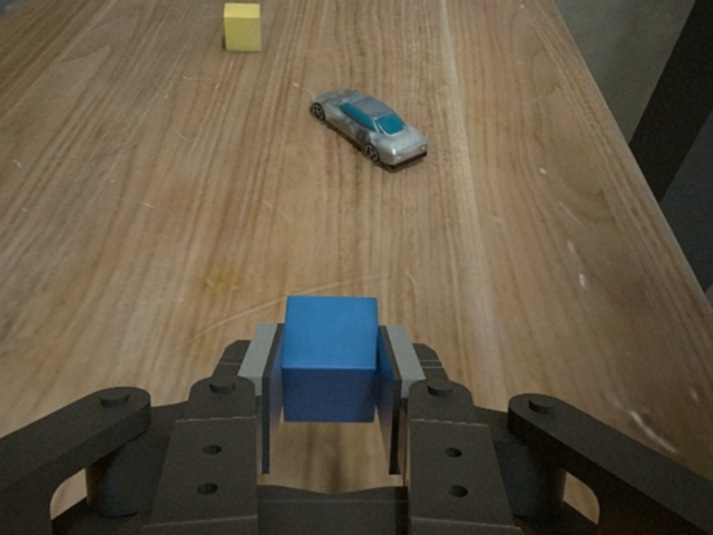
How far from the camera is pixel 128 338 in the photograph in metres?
0.243

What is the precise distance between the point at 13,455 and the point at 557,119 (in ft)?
1.275

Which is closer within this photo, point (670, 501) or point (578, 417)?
point (670, 501)

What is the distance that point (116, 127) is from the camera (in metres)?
0.353

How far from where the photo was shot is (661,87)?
2.578 feet

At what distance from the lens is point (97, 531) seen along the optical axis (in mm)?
99

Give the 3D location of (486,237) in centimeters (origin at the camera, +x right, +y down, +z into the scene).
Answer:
(6.8, -1.5, 30.5)

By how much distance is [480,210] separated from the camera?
0.322 m

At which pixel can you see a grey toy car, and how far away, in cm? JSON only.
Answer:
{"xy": [377, 119], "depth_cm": 34.3}

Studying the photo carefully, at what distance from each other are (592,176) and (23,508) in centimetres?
34.3

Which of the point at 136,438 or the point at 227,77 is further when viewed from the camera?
the point at 227,77

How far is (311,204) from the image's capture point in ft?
1.031

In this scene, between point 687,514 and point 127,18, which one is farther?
point 127,18

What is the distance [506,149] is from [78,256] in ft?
0.833

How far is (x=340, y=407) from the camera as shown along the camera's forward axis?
0.157 m

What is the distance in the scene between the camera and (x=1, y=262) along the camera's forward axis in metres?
0.268

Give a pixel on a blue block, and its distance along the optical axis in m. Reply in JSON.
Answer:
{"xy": [329, 351], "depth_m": 0.149}

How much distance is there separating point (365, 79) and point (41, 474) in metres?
0.379

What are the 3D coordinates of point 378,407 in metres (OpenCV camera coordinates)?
(0.006, 0.036, 0.150)

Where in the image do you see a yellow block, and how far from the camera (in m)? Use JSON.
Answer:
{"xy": [238, 31], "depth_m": 0.426}
